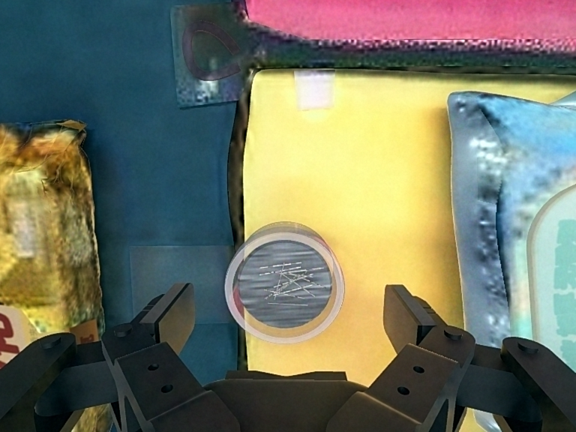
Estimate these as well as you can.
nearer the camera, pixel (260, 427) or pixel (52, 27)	pixel (260, 427)
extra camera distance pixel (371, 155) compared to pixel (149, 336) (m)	0.09
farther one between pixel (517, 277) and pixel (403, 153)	pixel (403, 153)
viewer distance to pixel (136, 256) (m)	0.20
